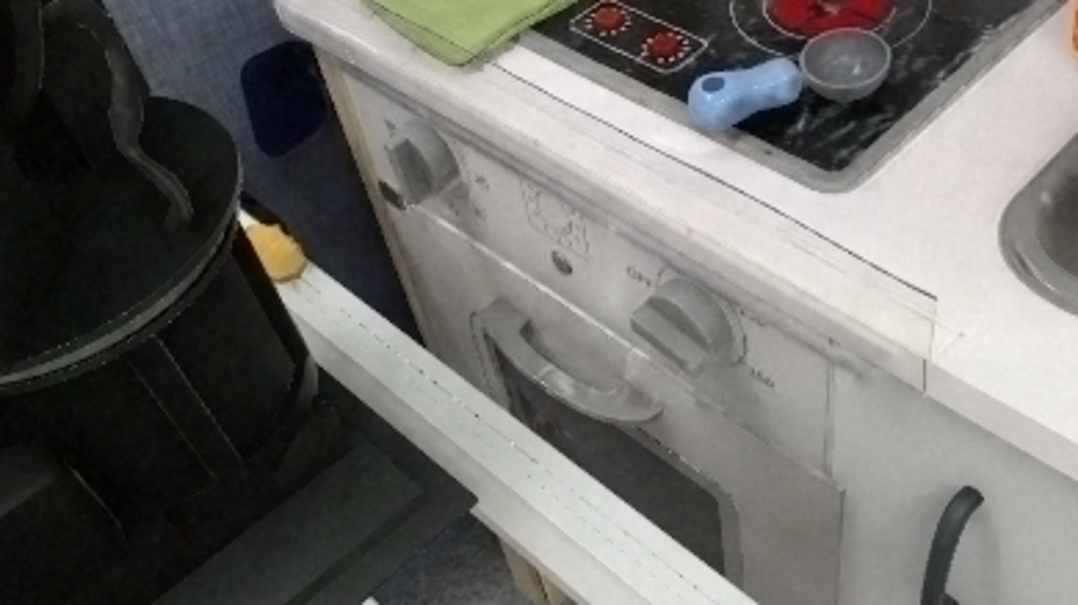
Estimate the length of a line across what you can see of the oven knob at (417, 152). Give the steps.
Real size ≈ 3.9 cm
Opposite edges: (403, 124), (438, 195)
Size in pixels = √((438 − 403)² + (195 − 124)²) = 79 px
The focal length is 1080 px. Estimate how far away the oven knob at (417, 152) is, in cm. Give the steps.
Distance from the camera = focal length × real size / size in pixels = 1080 × 3.9 / 79 = 53.3 cm
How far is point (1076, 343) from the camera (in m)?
0.359
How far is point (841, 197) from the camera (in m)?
0.417
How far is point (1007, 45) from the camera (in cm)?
46.7
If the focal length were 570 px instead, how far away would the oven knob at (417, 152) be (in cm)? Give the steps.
Distance from the camera = focal length × real size / size in pixels = 570 × 3.9 / 79 = 28.1 cm
